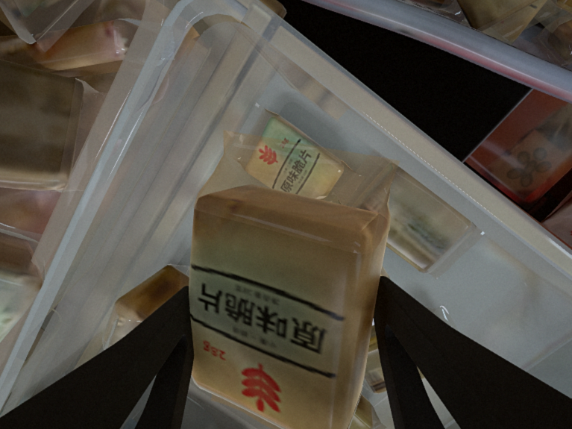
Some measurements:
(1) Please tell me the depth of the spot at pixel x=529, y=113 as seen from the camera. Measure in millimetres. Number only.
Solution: 423
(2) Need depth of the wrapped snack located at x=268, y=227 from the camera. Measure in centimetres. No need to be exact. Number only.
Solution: 9
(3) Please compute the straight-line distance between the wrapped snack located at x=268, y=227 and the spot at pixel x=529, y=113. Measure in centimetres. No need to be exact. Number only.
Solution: 46
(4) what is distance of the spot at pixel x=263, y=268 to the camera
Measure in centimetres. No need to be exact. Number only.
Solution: 9
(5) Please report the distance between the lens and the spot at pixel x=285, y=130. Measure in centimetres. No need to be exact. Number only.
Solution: 24
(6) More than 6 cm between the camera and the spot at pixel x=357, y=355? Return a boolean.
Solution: True
